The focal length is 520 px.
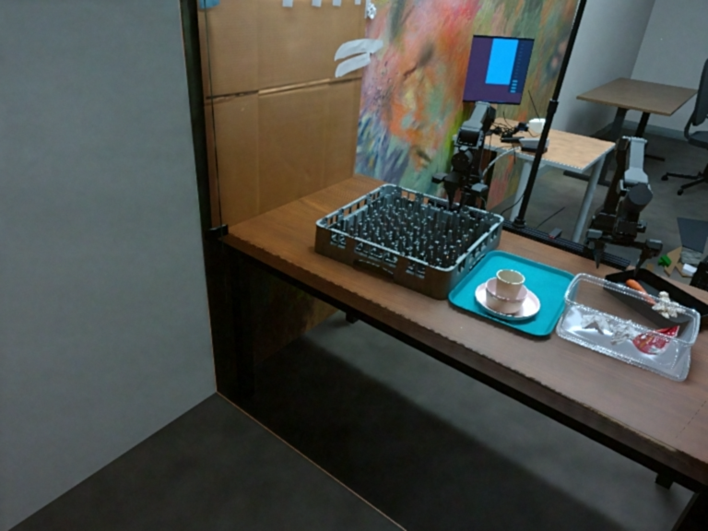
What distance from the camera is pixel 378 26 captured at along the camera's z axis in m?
2.17

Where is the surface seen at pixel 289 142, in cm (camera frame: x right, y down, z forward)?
(-24.6, -46.6, 195.6)

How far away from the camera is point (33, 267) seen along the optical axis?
1389 mm

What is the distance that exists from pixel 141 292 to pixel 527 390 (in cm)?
122.5

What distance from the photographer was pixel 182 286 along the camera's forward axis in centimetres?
182.7

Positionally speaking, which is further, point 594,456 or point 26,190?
point 594,456

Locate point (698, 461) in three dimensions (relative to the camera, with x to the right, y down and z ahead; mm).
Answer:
(717, 408, 1075)

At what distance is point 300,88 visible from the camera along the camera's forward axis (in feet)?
6.23

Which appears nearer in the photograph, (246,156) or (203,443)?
(246,156)

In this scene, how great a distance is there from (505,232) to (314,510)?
3.966 feet

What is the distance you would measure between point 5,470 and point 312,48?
169.4cm

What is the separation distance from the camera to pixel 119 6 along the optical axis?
132.5cm

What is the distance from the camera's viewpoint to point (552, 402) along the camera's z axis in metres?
1.20

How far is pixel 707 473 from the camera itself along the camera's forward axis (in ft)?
3.45

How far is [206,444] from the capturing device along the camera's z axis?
194.8 centimetres

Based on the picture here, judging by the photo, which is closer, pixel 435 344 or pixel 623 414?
pixel 623 414

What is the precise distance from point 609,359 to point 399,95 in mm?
1619
